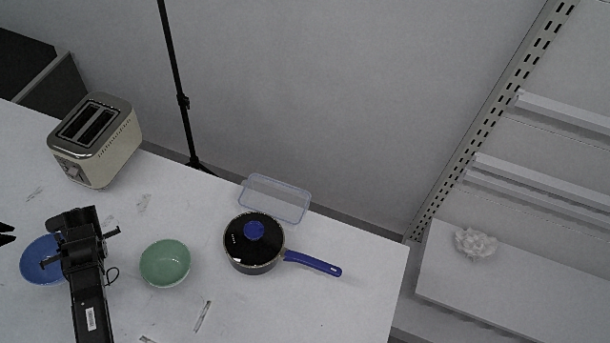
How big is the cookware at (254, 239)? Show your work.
Physical size ~ 16.2 cm
Edges: (223, 239), (284, 239)
Size in the image = 284 - 223 = 61 px
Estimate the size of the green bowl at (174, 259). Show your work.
Physical size ~ 13.0 cm
Edges: (139, 263), (191, 263)
Size in the image = 191 - 139 = 52 px
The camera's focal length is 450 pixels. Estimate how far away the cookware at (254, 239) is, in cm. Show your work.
Depth = focal length * physical size / size in the image = 450 * 16.2 / 61 = 119.5 cm
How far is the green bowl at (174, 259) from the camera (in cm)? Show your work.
Depth = focal length * physical size / size in the image = 450 * 13.0 / 52 = 112.5 cm
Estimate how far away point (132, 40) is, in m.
1.752
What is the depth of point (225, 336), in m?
1.118
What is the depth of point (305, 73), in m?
1.560
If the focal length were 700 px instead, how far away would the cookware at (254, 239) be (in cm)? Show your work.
Depth = focal length * physical size / size in the image = 700 * 16.2 / 61 = 185.9 cm
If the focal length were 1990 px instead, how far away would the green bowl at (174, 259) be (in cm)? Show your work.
Depth = focal length * physical size / size in the image = 1990 * 13.0 / 52 = 497.5 cm
